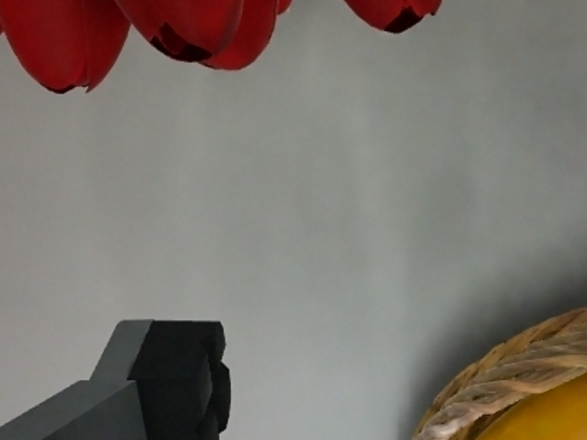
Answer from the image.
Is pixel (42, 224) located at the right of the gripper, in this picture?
no
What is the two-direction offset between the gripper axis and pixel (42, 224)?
left by 5.6 inches / down by 2.8 inches
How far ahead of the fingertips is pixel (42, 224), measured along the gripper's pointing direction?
approximately 7.1 inches
